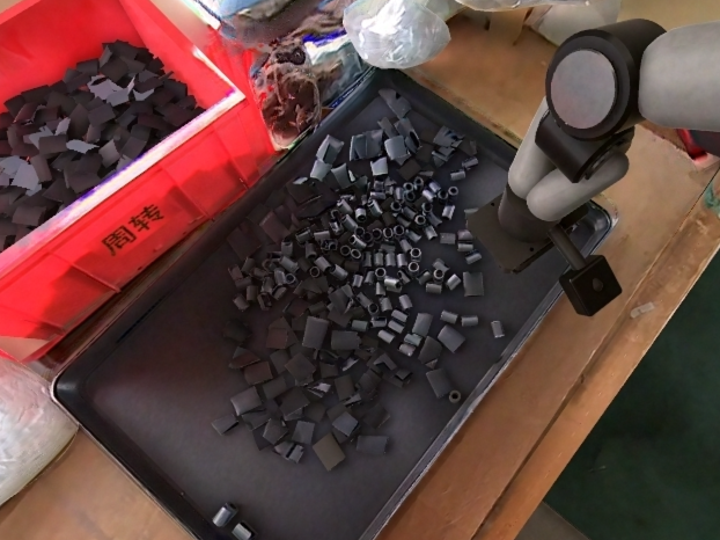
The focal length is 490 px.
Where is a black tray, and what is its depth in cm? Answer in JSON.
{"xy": [139, 415], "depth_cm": 57.1}
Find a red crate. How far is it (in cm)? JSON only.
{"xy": [83, 15], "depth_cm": 58.1}
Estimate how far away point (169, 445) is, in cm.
56.2
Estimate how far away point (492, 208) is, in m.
0.460
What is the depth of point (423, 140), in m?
0.677
